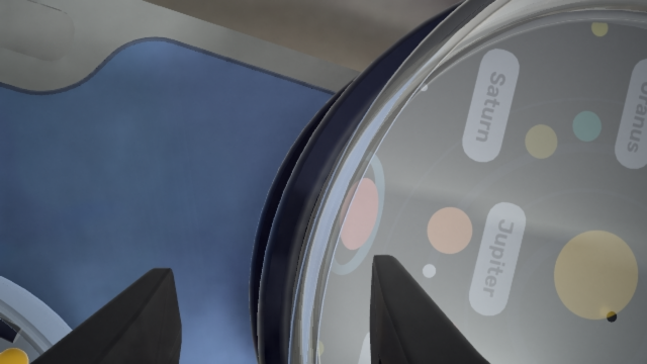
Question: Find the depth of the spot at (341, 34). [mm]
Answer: 237 mm

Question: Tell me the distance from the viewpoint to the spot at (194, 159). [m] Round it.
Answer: 0.19 m

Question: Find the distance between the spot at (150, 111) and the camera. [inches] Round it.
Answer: 7 in

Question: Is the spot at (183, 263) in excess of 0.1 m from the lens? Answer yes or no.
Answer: yes

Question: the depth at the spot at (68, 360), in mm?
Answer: 68 mm

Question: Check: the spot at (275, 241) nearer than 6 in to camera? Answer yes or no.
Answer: yes

